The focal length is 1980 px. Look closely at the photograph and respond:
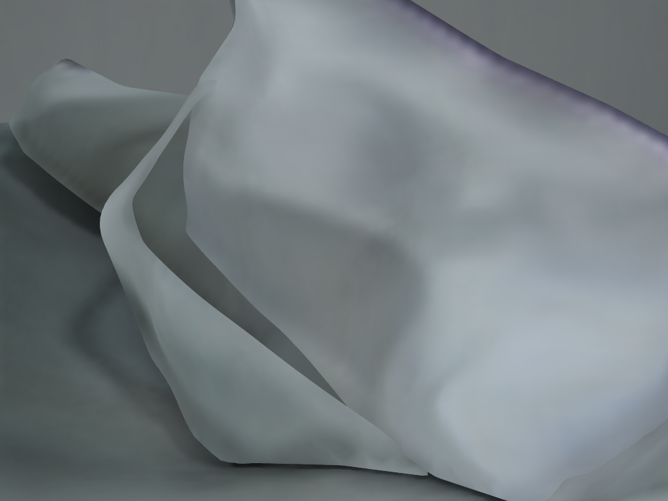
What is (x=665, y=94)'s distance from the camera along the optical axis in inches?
62.53

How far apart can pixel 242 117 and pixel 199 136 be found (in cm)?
1.0

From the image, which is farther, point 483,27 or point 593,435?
point 483,27

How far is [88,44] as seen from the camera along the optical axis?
1.368 m

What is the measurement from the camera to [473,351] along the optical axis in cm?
37.3

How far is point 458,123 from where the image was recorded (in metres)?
0.419

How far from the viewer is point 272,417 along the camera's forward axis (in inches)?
14.20

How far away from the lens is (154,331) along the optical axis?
1.224 ft

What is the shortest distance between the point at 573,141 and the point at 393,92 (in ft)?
0.141

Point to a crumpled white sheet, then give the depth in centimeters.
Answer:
(481, 210), 40.7 centimeters

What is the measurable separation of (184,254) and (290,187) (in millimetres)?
42

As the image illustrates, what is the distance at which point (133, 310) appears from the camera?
1.233 feet

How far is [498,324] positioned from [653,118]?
1239 mm

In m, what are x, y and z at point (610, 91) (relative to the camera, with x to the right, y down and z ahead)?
(0.218, -0.125, 1.565)

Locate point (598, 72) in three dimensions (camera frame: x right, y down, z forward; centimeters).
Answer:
(20.7, -14.0, 155.3)

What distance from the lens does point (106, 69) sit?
4.530 feet

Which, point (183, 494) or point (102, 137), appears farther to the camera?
point (102, 137)

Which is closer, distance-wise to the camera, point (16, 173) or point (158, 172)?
point (158, 172)
